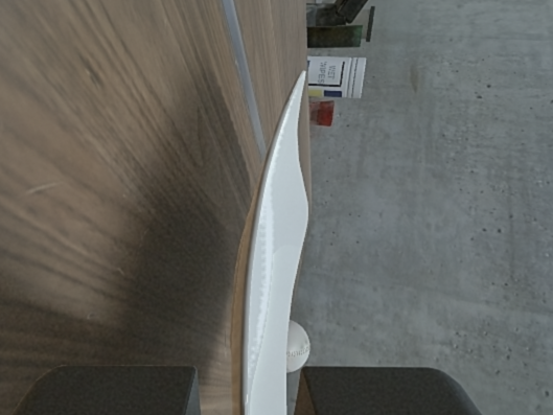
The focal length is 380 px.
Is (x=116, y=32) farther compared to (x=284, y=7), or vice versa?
(x=284, y=7)

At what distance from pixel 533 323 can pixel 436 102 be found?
69.4 cm

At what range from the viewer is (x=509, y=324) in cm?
94.0

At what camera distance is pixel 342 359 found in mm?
924

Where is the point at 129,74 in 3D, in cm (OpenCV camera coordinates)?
(-6.4, -5.7, 15.7)

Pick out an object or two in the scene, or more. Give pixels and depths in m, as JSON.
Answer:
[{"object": "white plate", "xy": [256, 315], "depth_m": 0.236}, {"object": "wipes canister", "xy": [336, 70], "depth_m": 1.016}]

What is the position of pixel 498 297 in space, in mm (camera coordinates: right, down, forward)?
(533, 219, 970)

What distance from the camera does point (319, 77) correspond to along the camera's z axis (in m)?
1.025

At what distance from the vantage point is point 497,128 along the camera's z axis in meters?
1.202

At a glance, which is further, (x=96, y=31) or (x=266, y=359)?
(x=266, y=359)

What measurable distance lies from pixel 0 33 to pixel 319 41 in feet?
2.054

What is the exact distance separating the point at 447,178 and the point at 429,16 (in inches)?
27.99

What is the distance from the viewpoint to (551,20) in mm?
1396

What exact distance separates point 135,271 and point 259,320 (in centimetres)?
9.9

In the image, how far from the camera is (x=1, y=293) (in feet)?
0.358

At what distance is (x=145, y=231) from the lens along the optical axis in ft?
0.623

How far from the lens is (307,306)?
98.7 centimetres

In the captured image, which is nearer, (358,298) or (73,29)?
(73,29)
